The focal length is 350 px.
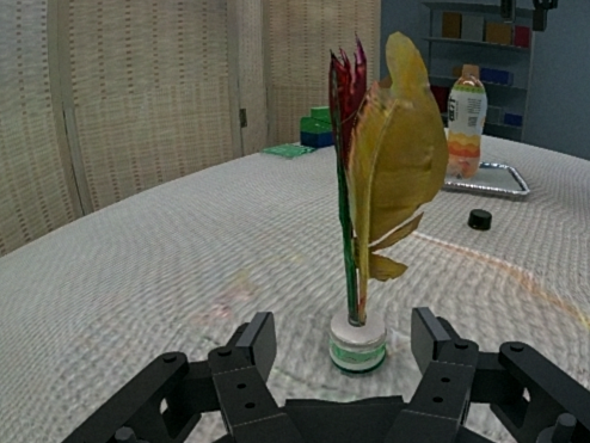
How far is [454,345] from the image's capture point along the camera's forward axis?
0.324 feet

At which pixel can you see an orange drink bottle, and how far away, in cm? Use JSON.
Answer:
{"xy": [467, 91], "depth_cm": 50.1}

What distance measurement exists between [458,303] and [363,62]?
0.680ft

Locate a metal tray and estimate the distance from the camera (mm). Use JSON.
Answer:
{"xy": [508, 192], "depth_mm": 489}

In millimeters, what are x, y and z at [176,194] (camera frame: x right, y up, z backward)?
(-204, 49, -573)

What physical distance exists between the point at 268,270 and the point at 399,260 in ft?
0.433

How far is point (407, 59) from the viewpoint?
6.33 inches

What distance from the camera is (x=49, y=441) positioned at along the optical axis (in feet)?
0.526

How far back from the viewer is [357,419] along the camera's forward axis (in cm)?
7.1

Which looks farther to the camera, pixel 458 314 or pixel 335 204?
pixel 335 204

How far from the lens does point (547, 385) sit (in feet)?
0.219

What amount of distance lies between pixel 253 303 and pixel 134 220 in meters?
0.292

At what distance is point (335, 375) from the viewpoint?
0.694 feet

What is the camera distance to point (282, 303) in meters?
0.287

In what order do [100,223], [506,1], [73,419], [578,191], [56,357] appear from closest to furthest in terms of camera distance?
[73,419] < [56,357] < [506,1] < [100,223] < [578,191]

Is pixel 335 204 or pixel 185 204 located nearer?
pixel 335 204

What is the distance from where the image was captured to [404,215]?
0.176 m

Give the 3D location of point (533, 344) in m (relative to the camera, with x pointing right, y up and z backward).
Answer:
(0.181, -0.093, -0.208)

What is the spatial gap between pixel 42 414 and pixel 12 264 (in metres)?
0.319
